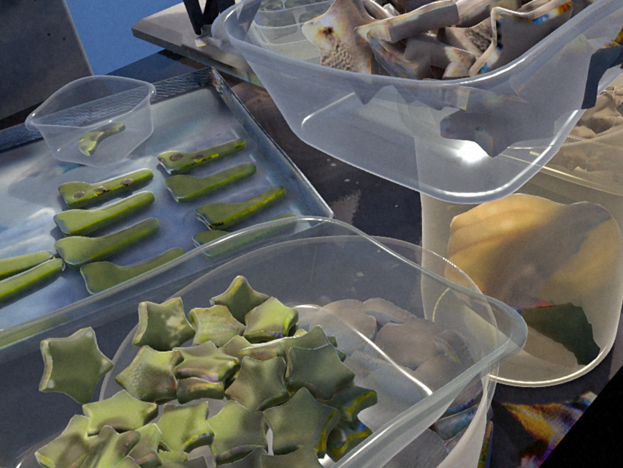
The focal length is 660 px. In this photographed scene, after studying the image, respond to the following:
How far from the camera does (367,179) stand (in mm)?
481

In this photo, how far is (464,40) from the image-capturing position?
22.9 cm

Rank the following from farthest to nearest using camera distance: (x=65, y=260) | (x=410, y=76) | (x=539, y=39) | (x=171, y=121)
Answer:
1. (x=171, y=121)
2. (x=65, y=260)
3. (x=410, y=76)
4. (x=539, y=39)

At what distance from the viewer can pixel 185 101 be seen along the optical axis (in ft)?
2.076

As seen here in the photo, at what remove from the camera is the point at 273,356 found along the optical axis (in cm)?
25.3

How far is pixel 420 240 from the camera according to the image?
1.369 ft

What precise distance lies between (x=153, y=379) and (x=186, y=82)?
0.454m

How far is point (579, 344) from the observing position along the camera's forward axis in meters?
0.296

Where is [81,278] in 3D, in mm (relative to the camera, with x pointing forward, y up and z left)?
(439, -30, 152)

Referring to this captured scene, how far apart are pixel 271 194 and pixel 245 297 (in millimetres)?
188

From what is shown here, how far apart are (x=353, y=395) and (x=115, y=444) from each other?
0.084 m

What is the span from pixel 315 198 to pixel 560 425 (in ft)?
0.702

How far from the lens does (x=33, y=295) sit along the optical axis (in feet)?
1.419

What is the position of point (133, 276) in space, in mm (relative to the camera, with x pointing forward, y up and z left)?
(420, -27, 112)

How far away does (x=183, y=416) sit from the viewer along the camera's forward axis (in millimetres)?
235

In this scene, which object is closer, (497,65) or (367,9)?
(497,65)

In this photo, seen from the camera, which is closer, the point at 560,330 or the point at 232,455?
the point at 232,455
